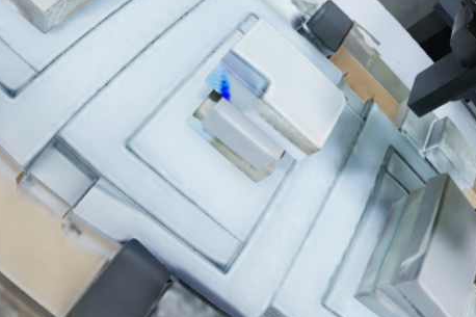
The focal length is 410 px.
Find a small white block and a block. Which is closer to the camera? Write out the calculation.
Small white block: pixel (283, 109), depth ~ 17.9 cm
Block: pixel (367, 288), depth ~ 23.3 cm
Compare the depths: 17.9 < 23.3
Closer to the camera: small white block
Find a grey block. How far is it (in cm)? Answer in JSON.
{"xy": [444, 240], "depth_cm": 21.7}
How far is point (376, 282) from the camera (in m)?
0.23
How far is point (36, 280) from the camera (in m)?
0.17
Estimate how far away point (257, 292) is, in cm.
21.1
